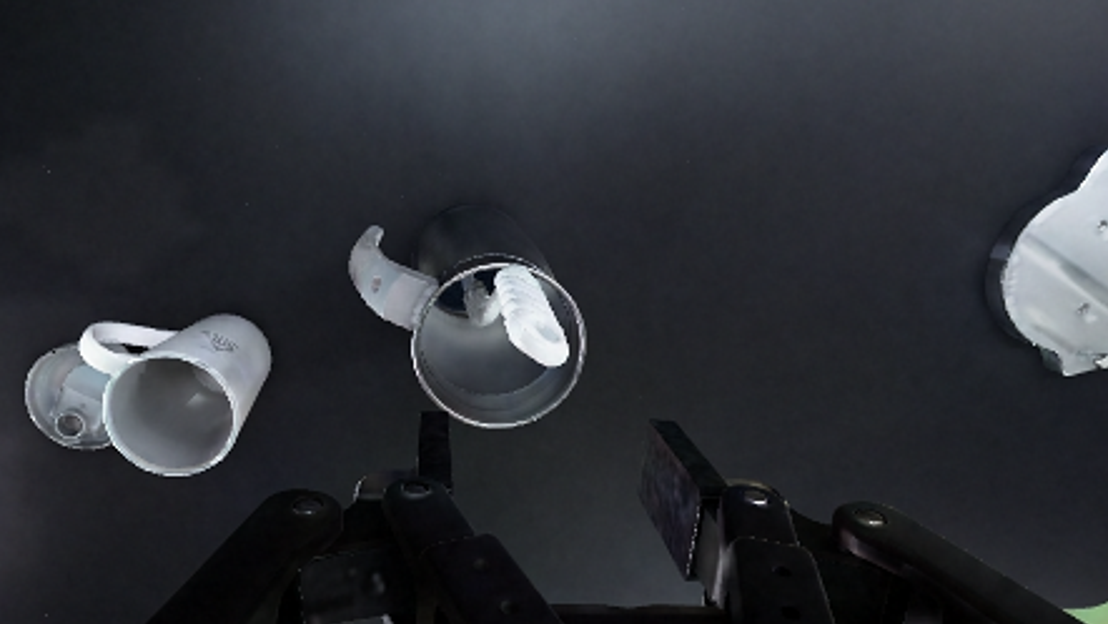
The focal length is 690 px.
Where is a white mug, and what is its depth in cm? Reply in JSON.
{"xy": [221, 359], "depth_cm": 45.4}
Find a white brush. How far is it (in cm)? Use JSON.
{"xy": [527, 299], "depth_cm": 24.7}
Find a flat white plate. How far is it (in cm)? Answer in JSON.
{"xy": [1081, 269], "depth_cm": 56.2}
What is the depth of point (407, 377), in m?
0.574
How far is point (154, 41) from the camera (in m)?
0.495
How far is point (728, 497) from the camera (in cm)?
12.8
